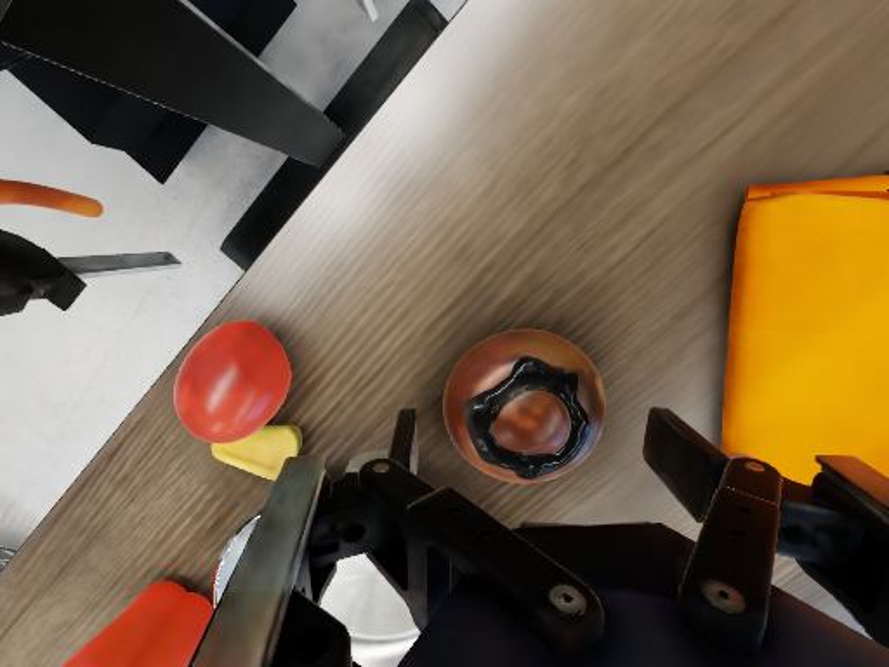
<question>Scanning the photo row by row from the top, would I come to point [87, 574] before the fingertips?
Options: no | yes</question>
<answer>no</answer>
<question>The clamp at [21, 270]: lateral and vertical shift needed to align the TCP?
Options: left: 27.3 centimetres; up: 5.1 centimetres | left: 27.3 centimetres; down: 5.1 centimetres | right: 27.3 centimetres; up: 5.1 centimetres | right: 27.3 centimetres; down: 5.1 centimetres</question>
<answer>left: 27.3 centimetres; up: 5.1 centimetres</answer>
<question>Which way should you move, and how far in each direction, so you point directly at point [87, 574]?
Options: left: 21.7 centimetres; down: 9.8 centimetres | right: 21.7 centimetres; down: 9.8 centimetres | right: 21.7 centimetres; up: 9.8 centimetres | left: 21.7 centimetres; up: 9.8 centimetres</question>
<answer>left: 21.7 centimetres; down: 9.8 centimetres</answer>
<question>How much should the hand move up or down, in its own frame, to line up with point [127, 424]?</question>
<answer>Down: 1.3 centimetres.</answer>
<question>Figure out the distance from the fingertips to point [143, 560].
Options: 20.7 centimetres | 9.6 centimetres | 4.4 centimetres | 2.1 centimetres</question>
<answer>20.7 centimetres</answer>
